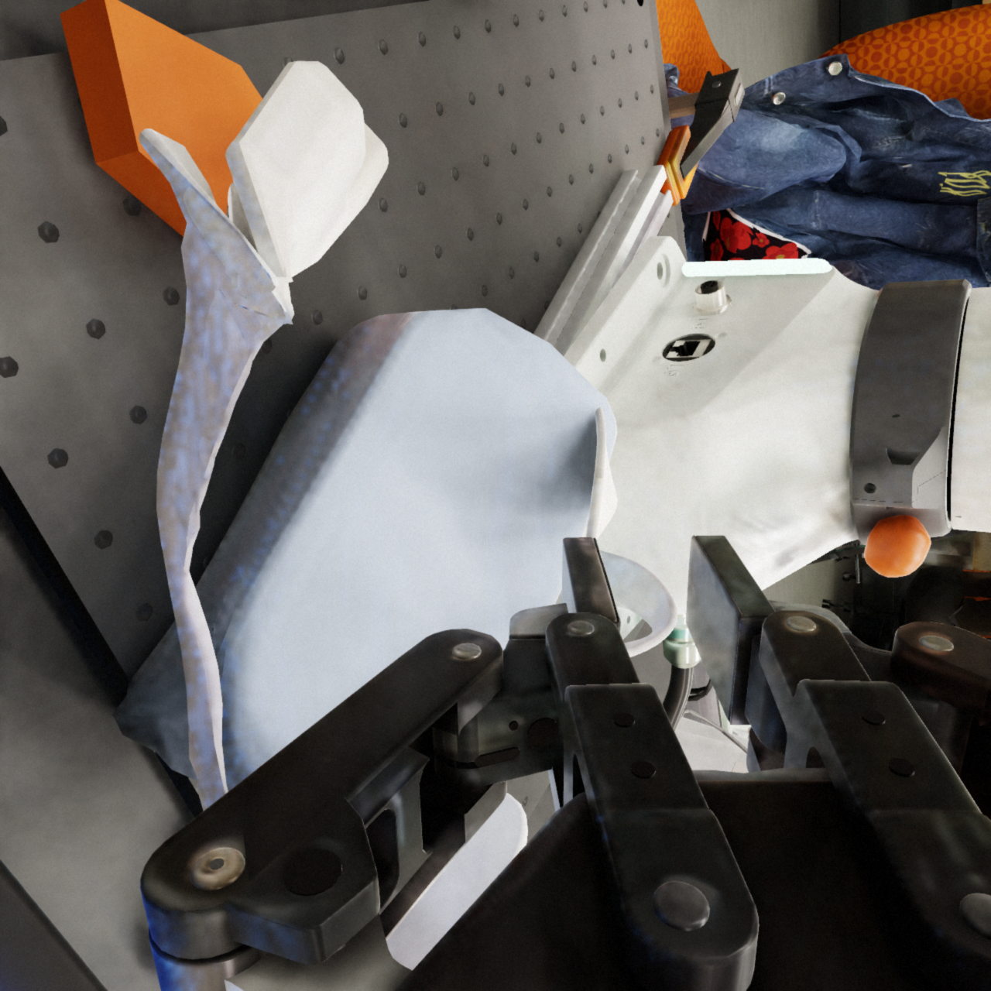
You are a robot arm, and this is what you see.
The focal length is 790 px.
Pointing the fingers straight at the spot at (165, 721) calls for a shift of 111 millimeters left and 42 millimeters down.
The blue-grey block at pixel (431, 524) is positioned to the gripper's left.
To line the gripper up with the spot at (644, 483), it needs to move 28 millimeters right.
Straight-line range from the fingertips to the spot at (605, 541): 173 millimeters.
Depth-wise, along the approach, the spot at (644, 483) lies in front of the fingers by 151 millimeters.
